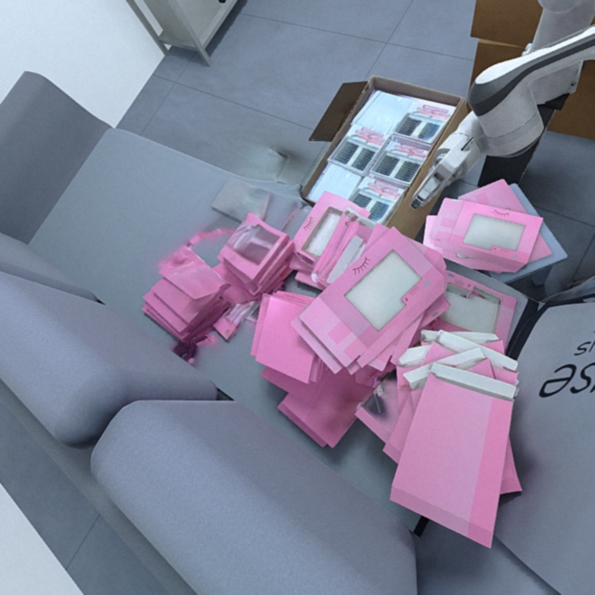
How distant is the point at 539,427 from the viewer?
66.5 cm

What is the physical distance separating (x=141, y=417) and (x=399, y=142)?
48.55 inches

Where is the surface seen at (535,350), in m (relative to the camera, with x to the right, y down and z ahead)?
(0.541, 0.121, 0.793)

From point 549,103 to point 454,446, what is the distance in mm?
1011

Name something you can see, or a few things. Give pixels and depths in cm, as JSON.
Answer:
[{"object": "lash tray", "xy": [425, 125], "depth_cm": 125.0}, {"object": "pink window box", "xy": [356, 301], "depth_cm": 79.0}]

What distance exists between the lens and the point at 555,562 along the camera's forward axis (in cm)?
53.7

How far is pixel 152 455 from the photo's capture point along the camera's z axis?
571mm

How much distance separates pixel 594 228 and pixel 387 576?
4.655ft

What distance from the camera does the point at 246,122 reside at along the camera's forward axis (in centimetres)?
197.1

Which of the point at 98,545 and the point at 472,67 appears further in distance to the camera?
the point at 472,67

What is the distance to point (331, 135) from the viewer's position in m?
1.350

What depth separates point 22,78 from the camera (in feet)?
4.757

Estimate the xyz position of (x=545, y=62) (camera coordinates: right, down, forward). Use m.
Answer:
(0.432, -0.410, 0.609)

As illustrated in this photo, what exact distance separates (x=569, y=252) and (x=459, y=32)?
48.37 inches

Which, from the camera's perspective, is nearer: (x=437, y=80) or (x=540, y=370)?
(x=540, y=370)

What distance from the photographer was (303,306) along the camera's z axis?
0.880 metres

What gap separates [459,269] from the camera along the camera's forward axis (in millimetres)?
955

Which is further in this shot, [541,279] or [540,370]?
[541,279]
